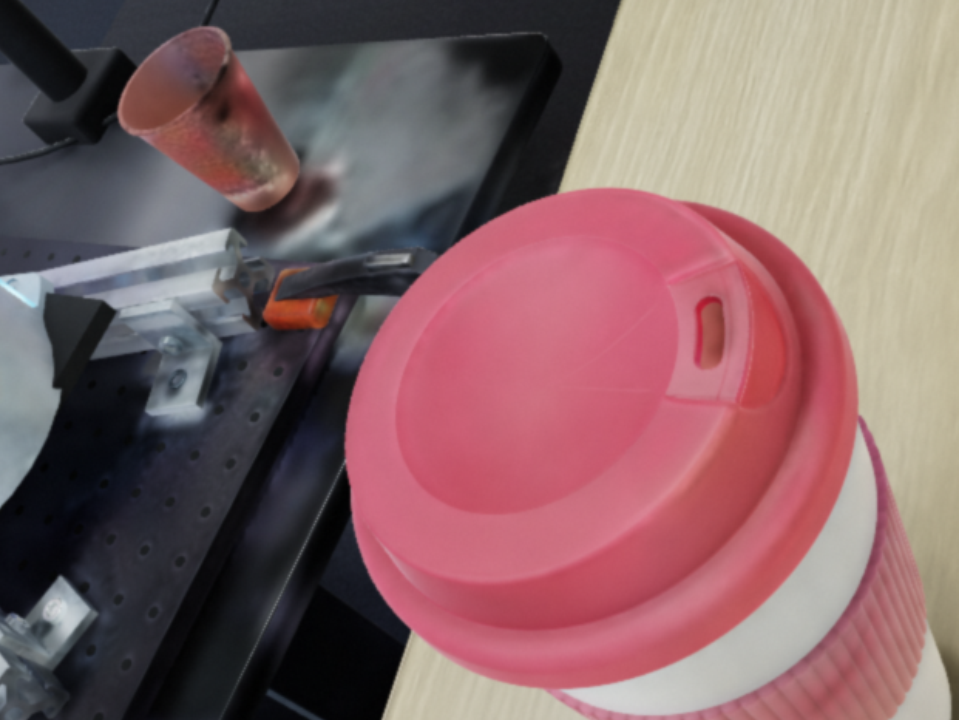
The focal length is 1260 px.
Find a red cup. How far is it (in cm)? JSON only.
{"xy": [198, 112], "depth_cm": 63.1}
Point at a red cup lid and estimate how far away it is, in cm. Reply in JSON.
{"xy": [689, 430], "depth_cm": 19.2}
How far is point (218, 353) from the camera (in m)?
0.633
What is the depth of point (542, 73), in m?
0.653
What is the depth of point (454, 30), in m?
1.981
